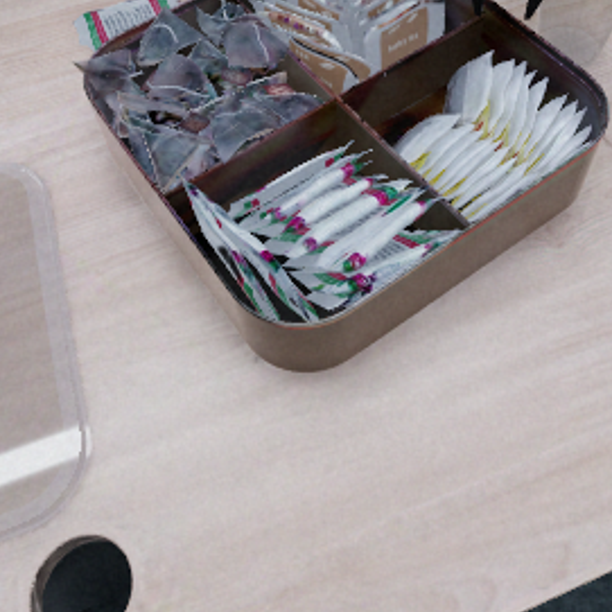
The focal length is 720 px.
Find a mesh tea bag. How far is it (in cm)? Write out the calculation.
Location: (251, 53)
Endpoints: (226, 55), (284, 55)
Apparent span = 284 - 226 = 58 px
Real span ≈ 3.7 cm
Depth = focal length * real span / apparent span = 720 * 3.7 / 58 = 45.9 cm
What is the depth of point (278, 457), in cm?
38.4
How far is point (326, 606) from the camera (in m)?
0.345
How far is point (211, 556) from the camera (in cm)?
35.9
